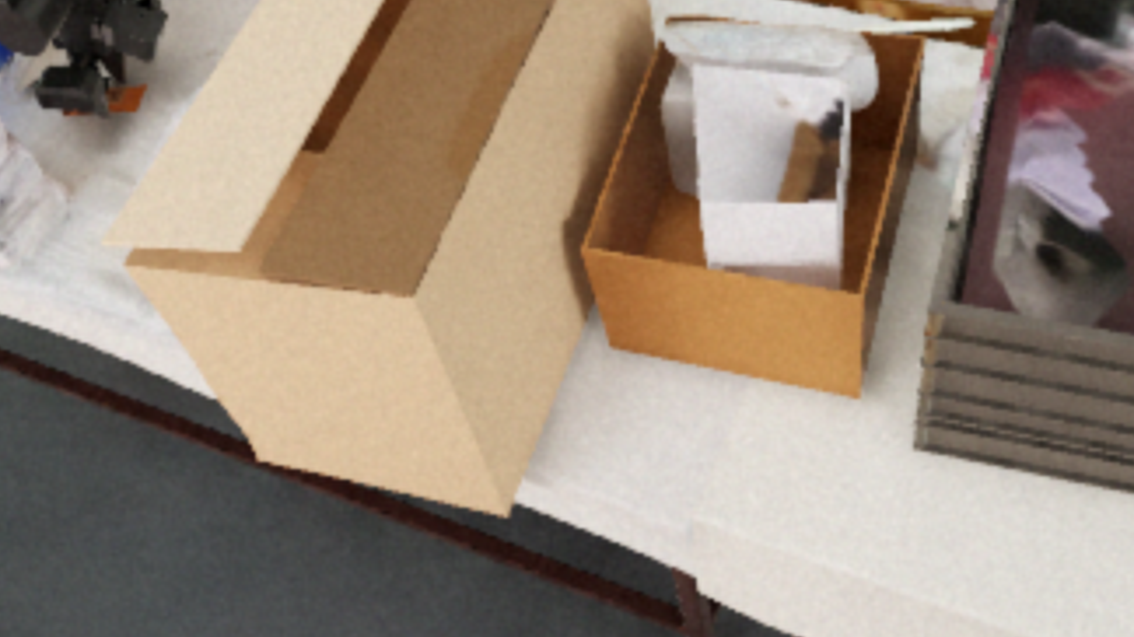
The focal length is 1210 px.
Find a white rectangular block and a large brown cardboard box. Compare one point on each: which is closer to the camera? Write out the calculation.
White rectangular block: at (768, 120), depth ≈ 96.5 cm
Large brown cardboard box: at (292, 197), depth ≈ 87.0 cm
Compare the depths: 87.0 < 96.5
Closer: large brown cardboard box
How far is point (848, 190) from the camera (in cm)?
118.2
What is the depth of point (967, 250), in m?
0.92
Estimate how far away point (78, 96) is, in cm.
127.0
